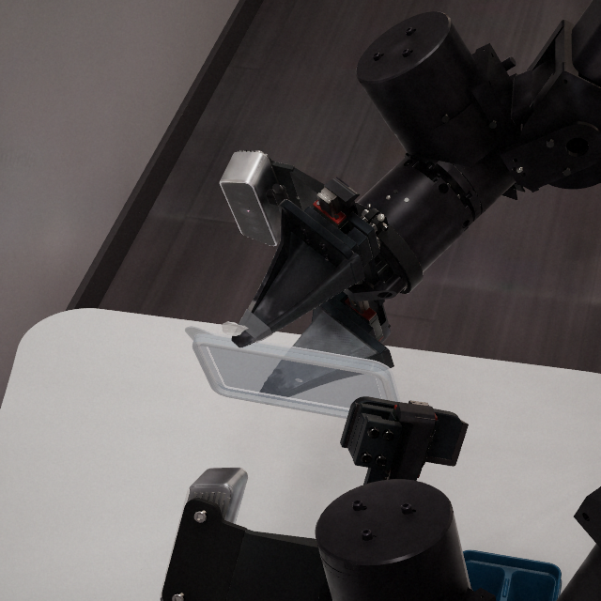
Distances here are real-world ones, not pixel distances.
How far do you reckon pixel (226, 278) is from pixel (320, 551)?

1632 mm

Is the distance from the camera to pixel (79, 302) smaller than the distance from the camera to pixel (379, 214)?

no

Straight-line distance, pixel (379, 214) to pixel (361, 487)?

275 mm

